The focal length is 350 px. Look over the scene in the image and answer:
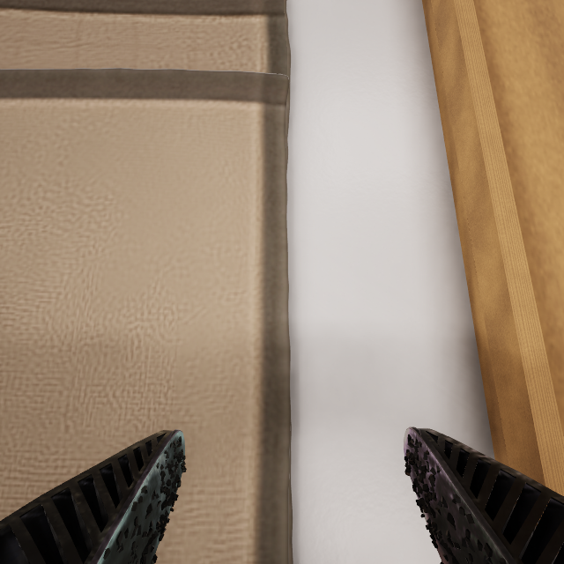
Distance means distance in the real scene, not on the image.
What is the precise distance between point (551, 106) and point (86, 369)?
220 millimetres

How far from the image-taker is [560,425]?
0.347ft

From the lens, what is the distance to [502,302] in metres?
0.120

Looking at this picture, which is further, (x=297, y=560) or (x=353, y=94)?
(x=353, y=94)

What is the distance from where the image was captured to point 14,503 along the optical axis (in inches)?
4.72

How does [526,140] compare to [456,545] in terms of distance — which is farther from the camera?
[526,140]

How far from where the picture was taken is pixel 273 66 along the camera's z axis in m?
0.166

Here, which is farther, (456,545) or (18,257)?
(18,257)

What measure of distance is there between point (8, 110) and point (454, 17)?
19.9 cm

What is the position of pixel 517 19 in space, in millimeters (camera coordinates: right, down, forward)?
(111, -123, 166)

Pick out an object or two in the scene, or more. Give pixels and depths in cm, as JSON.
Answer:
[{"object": "wooden tray wall", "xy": [498, 289], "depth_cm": 12.2}]

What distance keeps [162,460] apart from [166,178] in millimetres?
116

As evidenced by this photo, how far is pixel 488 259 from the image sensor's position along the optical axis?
0.418 feet

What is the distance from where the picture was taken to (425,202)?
0.499 feet

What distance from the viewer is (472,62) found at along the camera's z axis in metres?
0.140

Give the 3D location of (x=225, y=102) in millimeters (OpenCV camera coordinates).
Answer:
(-26, -81, 160)

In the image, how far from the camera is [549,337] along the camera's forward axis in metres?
0.129

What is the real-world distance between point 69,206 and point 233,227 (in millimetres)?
70
